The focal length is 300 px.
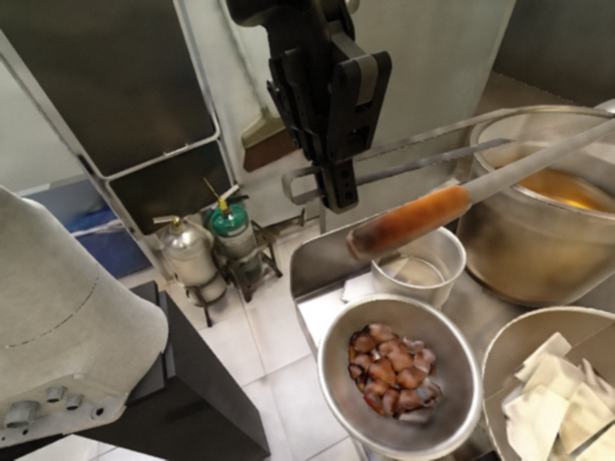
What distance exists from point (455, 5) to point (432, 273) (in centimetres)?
108.2

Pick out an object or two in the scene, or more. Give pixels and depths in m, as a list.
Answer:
- ladle (417, 215): 0.256 m
- broom (269, 133): 1.104 m
- steel fire extinguisher (186, 241): 1.044 m

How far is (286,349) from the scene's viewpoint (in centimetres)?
121.0

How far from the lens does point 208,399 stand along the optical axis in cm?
48.5

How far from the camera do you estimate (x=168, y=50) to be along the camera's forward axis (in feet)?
2.504

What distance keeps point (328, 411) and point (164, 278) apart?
933 mm

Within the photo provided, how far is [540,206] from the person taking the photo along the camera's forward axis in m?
0.313

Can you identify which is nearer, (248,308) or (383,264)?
(383,264)

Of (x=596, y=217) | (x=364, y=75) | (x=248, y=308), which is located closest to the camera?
(x=364, y=75)

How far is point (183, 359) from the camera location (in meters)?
0.432

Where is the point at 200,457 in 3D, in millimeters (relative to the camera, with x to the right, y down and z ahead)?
(-240, 508, 664)

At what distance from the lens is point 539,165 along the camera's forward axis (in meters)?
0.312

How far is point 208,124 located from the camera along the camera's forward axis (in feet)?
3.068

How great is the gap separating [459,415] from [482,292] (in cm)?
20.3

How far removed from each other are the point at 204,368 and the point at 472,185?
51.3 centimetres

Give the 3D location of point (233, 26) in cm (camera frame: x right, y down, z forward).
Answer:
(-21.4, -59.5, 86.5)

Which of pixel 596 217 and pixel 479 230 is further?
pixel 479 230

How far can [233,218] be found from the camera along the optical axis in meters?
1.084
